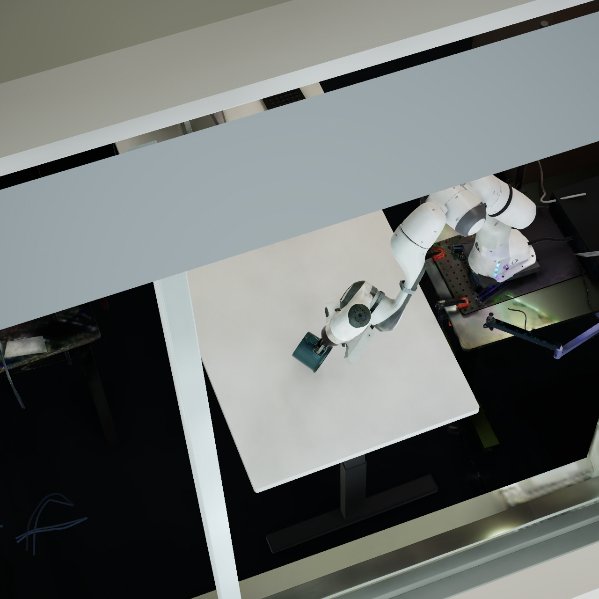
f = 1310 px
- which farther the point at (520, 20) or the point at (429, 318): point at (429, 318)
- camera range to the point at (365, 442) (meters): 4.14
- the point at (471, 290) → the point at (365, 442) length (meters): 0.67
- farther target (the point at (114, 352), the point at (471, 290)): point at (114, 352)
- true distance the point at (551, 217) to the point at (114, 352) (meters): 1.88
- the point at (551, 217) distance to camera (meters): 4.58
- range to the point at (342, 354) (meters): 4.33
